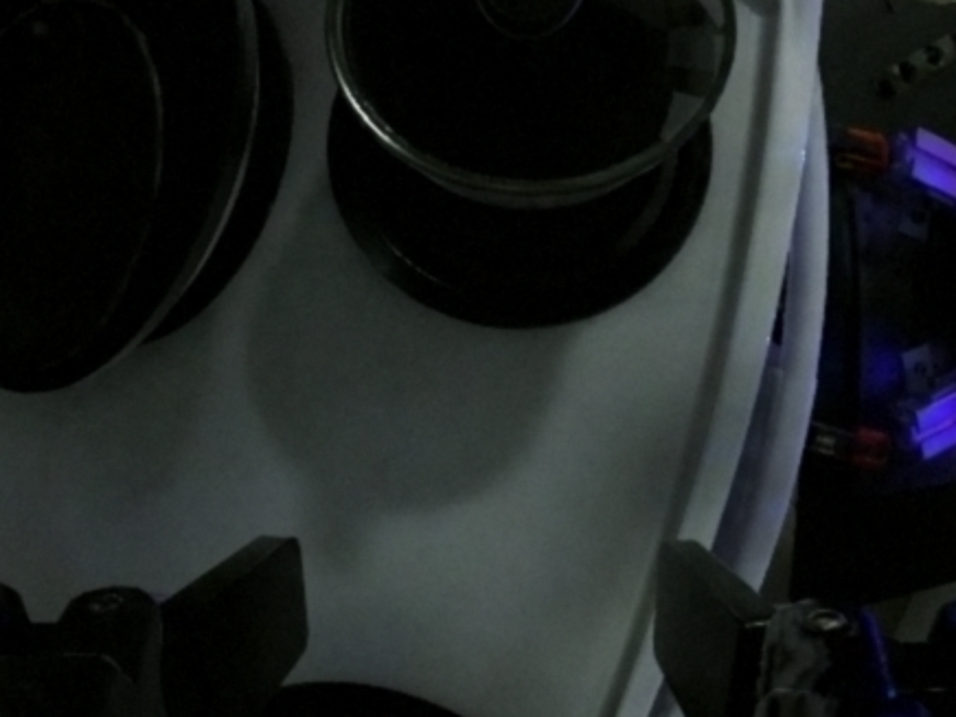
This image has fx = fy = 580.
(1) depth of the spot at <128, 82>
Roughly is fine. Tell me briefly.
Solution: It's about 22 cm away.
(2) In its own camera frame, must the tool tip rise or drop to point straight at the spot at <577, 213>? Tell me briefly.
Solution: Up in the wrist-cam view.
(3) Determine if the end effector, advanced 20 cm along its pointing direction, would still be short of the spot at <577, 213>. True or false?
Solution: false
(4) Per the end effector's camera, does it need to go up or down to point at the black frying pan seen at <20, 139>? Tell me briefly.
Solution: Move up in the image.
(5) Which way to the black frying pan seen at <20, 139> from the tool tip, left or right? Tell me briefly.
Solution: Left, I think.
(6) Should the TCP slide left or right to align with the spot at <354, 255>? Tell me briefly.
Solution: From what I can see, left.
